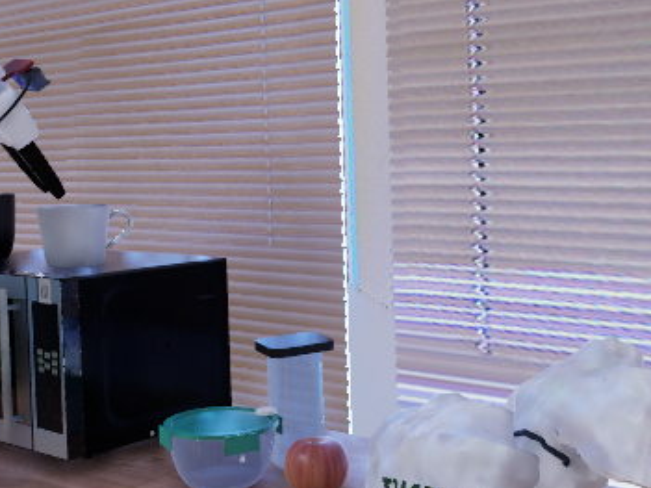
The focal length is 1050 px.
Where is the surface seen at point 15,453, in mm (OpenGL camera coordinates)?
(-432, -292, -1481)

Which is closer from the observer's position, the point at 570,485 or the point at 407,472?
the point at 570,485

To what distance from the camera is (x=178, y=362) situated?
1.51 meters

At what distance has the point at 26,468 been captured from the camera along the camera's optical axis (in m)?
1.41

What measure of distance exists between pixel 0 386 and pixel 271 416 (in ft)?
1.34

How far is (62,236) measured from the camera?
146.3 cm

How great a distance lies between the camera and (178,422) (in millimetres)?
1322

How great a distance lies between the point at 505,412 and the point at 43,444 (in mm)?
699

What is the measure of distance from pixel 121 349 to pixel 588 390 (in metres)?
0.75

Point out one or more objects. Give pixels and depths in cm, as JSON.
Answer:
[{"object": "apple", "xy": [314, 470], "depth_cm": 121.9}, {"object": "clear bowl", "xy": [188, 459], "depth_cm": 127.1}, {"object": "white mug", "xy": [86, 247], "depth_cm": 147.3}, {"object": "white plastic bag", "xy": [577, 438], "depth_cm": 85.0}]

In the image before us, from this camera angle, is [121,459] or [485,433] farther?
[121,459]

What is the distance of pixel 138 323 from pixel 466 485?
0.65 metres

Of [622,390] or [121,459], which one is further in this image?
[121,459]

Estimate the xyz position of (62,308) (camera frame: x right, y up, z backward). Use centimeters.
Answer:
(-33.8, -8.3, -135.6)

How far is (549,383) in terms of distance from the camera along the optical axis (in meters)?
0.93

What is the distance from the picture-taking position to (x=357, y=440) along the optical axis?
149.8 cm

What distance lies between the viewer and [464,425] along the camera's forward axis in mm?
968

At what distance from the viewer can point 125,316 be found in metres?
1.44
